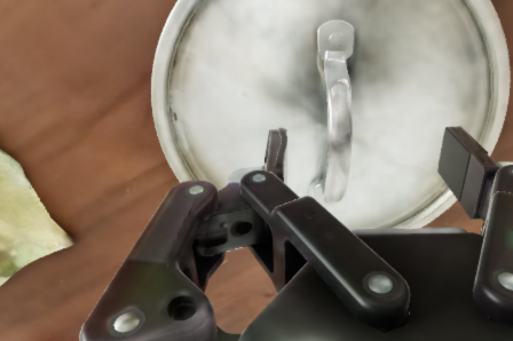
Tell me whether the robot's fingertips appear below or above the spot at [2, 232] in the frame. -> above
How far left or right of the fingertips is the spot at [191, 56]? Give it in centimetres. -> left by 8.1 cm
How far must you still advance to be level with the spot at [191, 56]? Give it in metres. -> 0.046 m
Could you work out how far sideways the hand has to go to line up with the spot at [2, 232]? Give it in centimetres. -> left by 22.4 cm
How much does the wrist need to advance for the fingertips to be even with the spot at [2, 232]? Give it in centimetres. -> 5.6 cm
